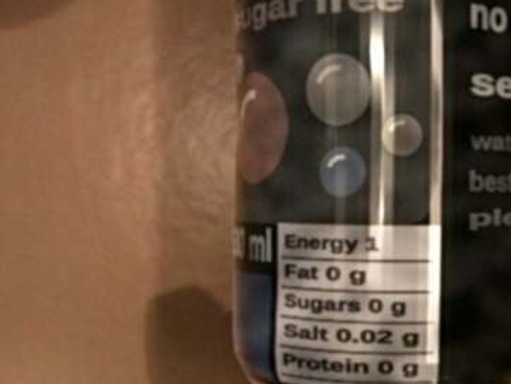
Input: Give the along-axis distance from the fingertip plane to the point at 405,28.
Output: 0.043 m.
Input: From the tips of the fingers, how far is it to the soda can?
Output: 0.038 m.
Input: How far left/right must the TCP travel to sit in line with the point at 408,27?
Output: Right by 0.005 m.
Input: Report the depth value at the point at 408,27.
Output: 0.141 m.
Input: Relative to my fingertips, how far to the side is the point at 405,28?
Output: Right by 0.005 m.
